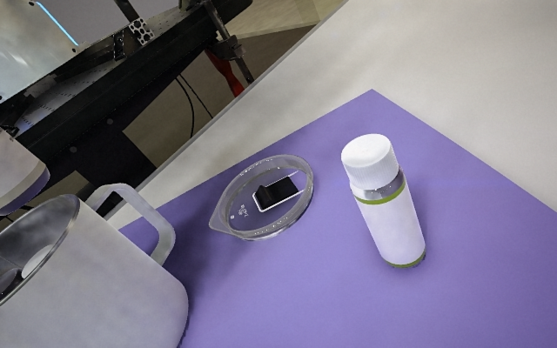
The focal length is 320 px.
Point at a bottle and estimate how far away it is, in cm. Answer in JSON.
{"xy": [404, 248], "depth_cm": 16.0}
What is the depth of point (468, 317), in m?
0.145
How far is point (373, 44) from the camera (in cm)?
39.1
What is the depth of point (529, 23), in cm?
28.4
